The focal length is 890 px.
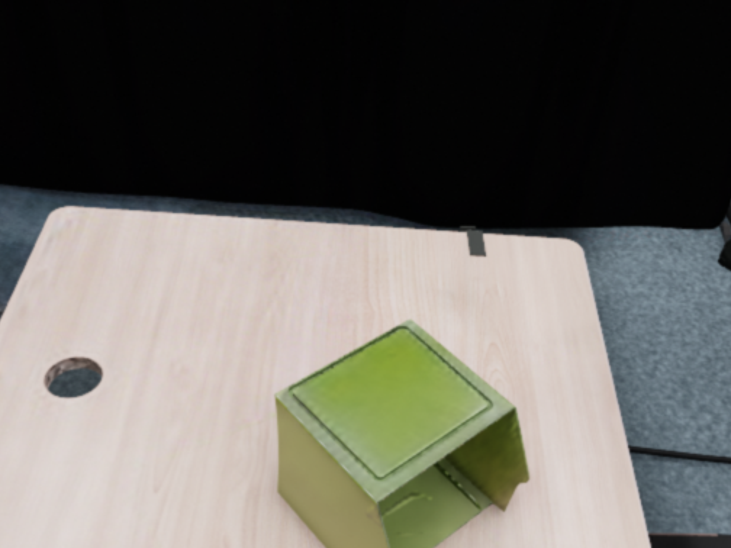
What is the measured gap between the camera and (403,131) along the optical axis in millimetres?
1894

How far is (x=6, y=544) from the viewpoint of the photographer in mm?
710

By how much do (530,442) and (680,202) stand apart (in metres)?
1.39

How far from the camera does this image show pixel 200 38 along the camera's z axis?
1.84 m

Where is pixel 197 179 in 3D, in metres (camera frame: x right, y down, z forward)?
(-0.368, -0.209, 2.021)

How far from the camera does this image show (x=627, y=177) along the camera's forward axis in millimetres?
1995

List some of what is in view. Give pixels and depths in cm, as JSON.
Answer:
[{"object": "green storage box", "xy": [414, 441], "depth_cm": 64.4}]

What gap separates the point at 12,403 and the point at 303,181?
4.132 ft

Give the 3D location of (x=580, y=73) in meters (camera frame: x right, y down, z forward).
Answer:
(0.442, -0.412, 1.815)

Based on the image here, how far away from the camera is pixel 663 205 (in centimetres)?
203.9

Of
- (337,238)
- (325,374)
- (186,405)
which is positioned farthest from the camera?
(337,238)

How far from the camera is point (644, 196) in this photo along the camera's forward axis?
6.642 ft

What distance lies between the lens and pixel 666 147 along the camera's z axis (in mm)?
1944

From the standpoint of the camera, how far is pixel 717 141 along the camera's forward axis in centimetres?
191.8

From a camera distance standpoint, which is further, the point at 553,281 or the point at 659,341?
the point at 659,341

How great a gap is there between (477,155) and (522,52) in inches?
9.95

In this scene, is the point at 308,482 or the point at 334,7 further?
the point at 334,7

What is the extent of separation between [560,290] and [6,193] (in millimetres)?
1469
